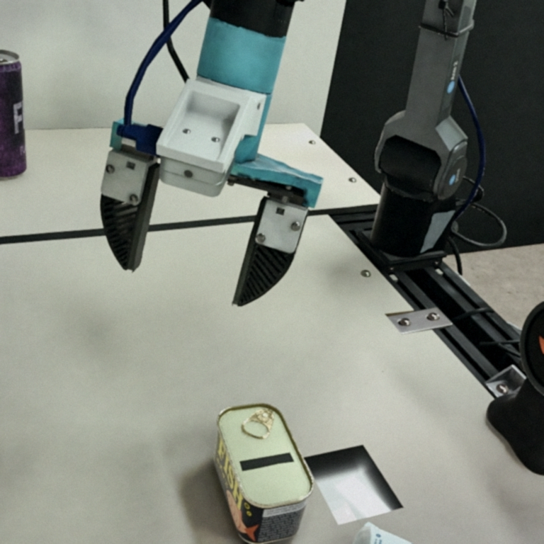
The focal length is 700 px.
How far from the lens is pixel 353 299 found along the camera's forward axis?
32.21 inches

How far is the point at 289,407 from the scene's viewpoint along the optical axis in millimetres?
655

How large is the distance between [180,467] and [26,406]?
148mm

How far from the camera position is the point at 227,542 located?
0.527 metres

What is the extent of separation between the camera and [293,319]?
0.769 m

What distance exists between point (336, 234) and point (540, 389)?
0.388 m

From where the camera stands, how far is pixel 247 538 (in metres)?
0.524

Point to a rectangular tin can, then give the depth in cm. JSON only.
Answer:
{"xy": [261, 508], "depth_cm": 50.1}

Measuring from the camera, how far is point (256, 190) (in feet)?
3.325

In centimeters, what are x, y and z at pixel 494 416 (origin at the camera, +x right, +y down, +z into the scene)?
(21.1, 13.7, 66.8)

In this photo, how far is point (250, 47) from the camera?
0.478m

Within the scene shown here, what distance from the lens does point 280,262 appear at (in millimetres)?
549

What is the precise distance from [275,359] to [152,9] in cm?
61.2

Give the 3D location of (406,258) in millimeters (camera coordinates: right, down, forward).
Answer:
(169, -17, 887)

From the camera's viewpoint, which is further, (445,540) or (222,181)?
(445,540)

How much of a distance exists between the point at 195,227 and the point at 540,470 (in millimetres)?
495

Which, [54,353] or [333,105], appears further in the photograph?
[333,105]

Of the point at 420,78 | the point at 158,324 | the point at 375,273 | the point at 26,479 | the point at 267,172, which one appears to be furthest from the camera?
the point at 375,273
